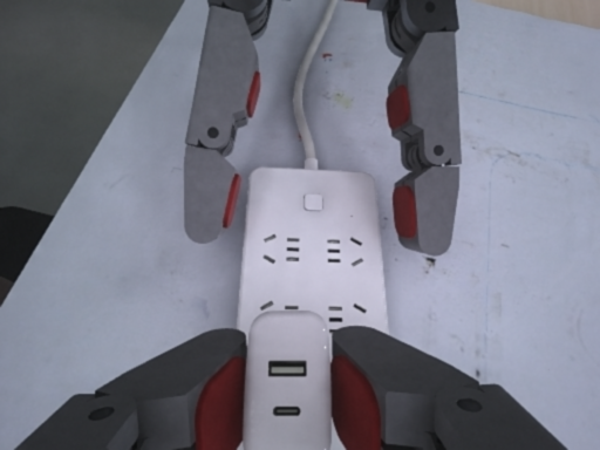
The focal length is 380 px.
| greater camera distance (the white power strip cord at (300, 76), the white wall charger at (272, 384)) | The white power strip cord. |
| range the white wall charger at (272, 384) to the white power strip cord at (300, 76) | 11 inches. |
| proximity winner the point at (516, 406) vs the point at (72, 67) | The point at (516, 406). |
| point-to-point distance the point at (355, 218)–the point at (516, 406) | 6 inches. |
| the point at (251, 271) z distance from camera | 9 inches. |
